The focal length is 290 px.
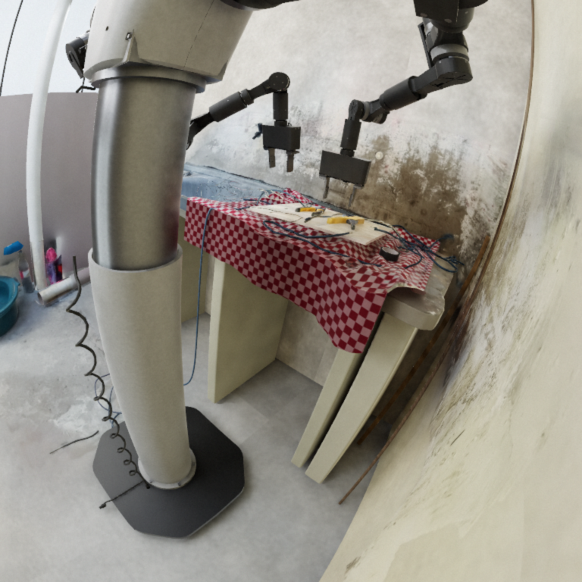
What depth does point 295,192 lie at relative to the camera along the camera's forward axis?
109.0cm

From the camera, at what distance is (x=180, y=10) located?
207 millimetres

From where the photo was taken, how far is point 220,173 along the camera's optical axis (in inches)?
53.73

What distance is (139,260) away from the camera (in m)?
0.401

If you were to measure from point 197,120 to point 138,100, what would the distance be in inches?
21.76

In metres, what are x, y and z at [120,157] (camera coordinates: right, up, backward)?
(-0.233, 0.182, -0.315)

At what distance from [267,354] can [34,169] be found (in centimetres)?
175.9

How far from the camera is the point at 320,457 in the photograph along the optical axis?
34.19 inches

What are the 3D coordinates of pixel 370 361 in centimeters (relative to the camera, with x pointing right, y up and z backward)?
(19.0, -17.0, -65.9)

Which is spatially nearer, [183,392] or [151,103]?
[151,103]

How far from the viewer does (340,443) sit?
2.607ft

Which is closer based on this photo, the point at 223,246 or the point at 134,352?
the point at 134,352

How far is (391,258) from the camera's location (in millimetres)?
653

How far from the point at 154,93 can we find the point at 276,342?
1269 mm

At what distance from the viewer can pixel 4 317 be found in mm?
1044

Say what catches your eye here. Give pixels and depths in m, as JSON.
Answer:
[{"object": "thin brown rod", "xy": [410, 412], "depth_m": 0.727}, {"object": "brown stick", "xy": [404, 385], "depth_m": 1.003}]

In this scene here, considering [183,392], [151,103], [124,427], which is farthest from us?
[124,427]

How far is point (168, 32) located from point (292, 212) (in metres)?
0.616
